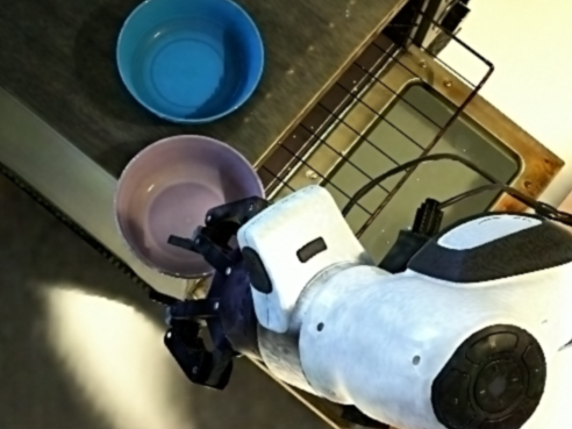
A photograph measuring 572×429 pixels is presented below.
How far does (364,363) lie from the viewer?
0.819m

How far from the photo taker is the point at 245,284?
93.7cm

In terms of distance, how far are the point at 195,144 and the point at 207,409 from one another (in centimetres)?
32.8

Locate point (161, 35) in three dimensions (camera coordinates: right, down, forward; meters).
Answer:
(-0.103, -0.148, 1.183)

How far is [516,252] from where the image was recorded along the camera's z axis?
0.849 m

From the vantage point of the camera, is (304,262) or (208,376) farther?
(208,376)

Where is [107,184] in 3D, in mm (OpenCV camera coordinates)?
(-147, -25, 1178)

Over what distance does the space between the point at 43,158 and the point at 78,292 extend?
0.174 m

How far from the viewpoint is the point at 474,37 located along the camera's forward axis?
1.506 meters

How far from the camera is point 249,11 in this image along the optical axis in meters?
1.205

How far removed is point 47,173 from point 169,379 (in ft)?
0.755

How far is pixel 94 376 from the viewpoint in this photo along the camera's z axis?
1349 millimetres

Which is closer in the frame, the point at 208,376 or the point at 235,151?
the point at 208,376

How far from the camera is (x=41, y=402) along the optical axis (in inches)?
52.60

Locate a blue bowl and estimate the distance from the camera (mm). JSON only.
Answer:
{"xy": [173, 63], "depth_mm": 1179}

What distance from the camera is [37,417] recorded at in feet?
4.367

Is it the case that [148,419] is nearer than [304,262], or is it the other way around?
[304,262]

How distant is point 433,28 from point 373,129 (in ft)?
0.377
